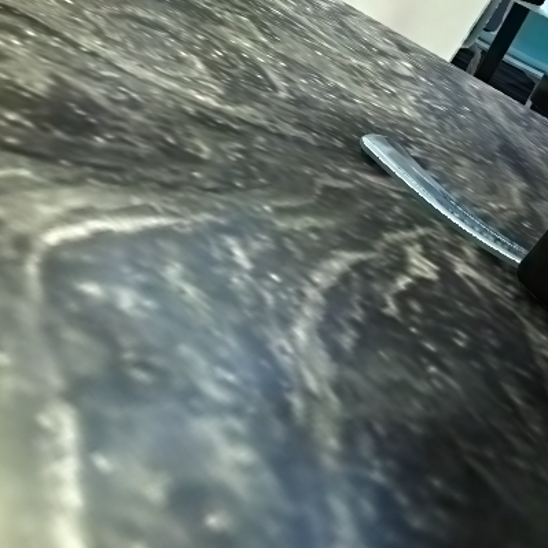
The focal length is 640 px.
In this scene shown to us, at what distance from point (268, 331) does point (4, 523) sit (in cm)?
6.0

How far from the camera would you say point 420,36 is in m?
1.627

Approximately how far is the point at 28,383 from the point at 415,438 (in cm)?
6.5

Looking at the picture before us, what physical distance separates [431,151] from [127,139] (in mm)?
116

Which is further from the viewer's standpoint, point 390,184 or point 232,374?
point 390,184

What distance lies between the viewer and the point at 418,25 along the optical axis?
162.9 cm

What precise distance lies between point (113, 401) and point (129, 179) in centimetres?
6.8

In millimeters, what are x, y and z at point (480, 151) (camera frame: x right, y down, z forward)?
(77, -46, 251)

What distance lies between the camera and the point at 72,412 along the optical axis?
0.299 feet

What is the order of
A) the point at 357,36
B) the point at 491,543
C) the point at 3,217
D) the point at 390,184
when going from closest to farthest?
the point at 491,543
the point at 3,217
the point at 390,184
the point at 357,36

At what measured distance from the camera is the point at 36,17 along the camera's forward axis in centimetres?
20.8

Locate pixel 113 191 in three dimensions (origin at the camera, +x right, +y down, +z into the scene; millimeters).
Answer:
(-36, -18, 142)

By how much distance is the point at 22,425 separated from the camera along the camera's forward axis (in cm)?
8.7

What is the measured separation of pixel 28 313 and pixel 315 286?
61 mm

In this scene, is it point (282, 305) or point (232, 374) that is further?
point (282, 305)

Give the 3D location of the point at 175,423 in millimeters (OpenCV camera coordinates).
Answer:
(-15, 23, 96)

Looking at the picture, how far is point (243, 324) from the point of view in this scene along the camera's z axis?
0.121 metres

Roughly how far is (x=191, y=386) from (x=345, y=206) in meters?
0.087

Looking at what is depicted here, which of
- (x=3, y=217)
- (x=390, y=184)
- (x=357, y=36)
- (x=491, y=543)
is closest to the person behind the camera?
(x=491, y=543)

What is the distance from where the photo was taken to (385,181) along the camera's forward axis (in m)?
0.198

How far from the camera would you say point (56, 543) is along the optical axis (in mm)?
75

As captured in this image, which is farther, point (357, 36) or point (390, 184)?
point (357, 36)

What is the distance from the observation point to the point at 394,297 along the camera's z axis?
0.483 feet
